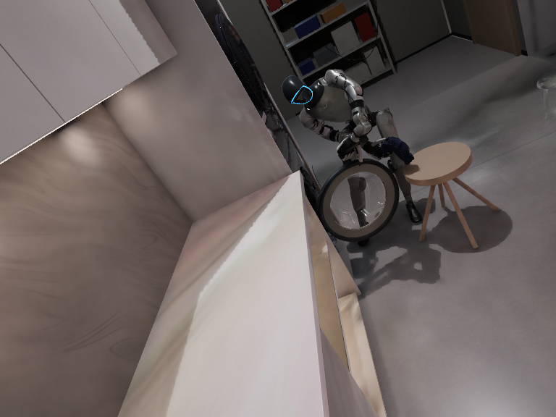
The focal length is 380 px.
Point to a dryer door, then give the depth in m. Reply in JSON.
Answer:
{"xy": [234, 43], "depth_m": 1.637}

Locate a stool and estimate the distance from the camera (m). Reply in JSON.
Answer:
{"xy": [420, 172], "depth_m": 1.942}

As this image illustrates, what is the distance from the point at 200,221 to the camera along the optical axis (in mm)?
1822

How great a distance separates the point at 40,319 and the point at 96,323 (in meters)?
0.173

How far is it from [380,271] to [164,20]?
5.473 feet

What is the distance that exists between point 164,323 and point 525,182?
6.908 feet

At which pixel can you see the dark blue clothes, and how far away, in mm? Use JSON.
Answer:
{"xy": [393, 142], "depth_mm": 1944}

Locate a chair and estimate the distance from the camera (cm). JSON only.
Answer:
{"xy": [547, 82], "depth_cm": 233.3}

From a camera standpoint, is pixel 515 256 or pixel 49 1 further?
pixel 515 256

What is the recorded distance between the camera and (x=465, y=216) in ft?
7.228

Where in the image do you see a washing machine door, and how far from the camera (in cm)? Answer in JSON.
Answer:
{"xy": [341, 199], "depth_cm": 193.1}

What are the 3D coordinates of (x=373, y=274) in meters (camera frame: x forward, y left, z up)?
(2.196, -0.559, -0.382)

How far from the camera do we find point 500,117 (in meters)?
2.850

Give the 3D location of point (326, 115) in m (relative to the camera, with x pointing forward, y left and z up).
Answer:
(2.033, -0.260, 0.502)

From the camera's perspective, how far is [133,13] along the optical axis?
1236 mm

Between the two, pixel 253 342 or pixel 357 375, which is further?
pixel 357 375

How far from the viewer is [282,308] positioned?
3.381ft

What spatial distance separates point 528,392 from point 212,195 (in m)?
1.474

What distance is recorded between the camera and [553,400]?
4.242ft

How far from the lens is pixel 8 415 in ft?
2.557

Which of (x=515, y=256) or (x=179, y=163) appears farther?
(x=515, y=256)

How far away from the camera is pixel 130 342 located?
116.7 centimetres
